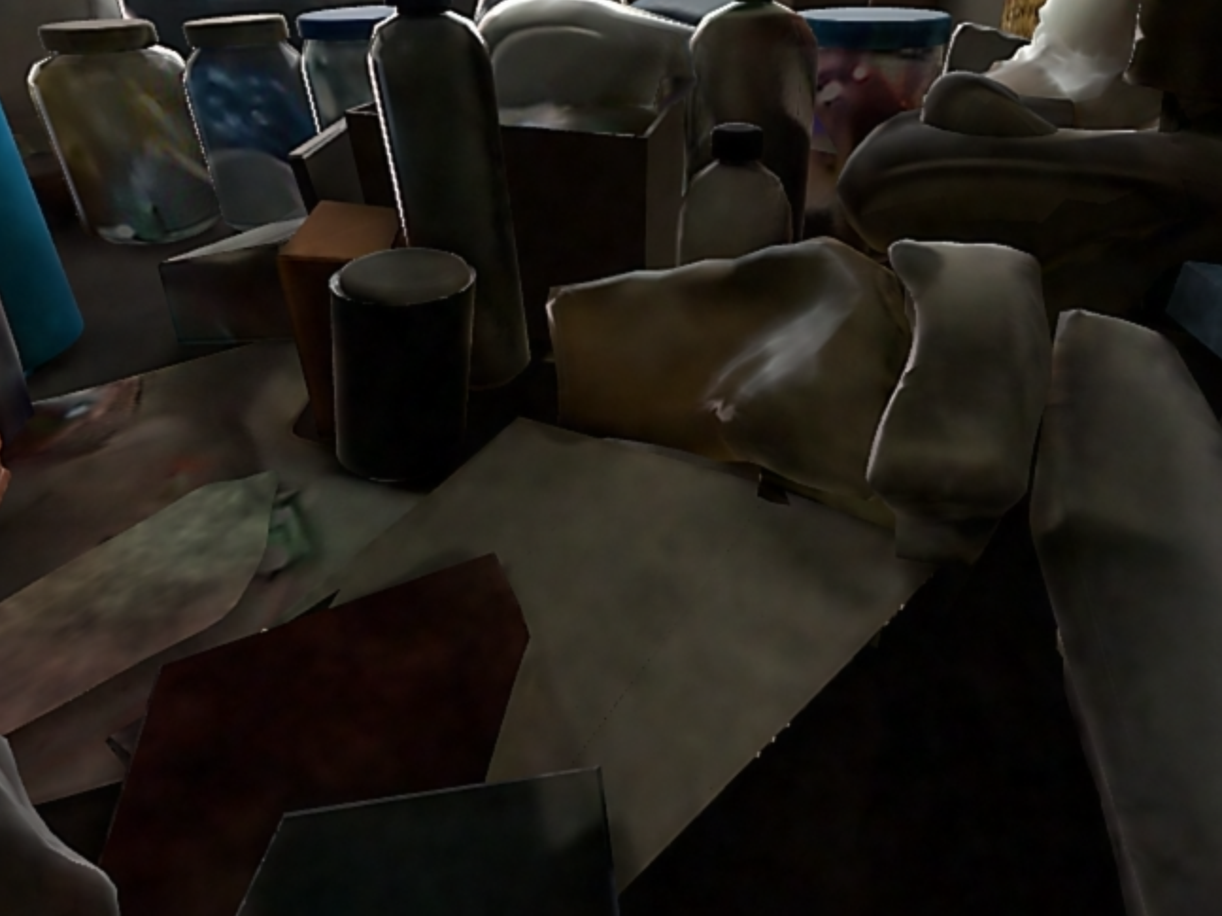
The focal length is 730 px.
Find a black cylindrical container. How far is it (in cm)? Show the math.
Location: (373, 357)
Endpoints: (334, 371), (470, 371)
Size in pixels = 470 - 334 = 136 px
Real size ~ 5.3 cm
Distance = focal length * real size / size in pixels = 730 * 5.3 / 136 = 28.4 cm
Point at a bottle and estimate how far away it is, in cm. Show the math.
Location: (450, 129)
Endpoints: (419, 7), (494, 386)
Size in pixels = sqrt((494 - 419)**2 + (386 - 7)**2) = 386 px
Real size ~ 17.4 cm
Distance = focal length * real size / size in pixels = 730 * 17.4 / 386 = 32.9 cm
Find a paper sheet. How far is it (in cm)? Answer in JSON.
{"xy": [669, 688], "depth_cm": 19.0}
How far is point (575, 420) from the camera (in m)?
0.303
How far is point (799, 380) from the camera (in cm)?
25.1
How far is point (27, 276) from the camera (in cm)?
38.9
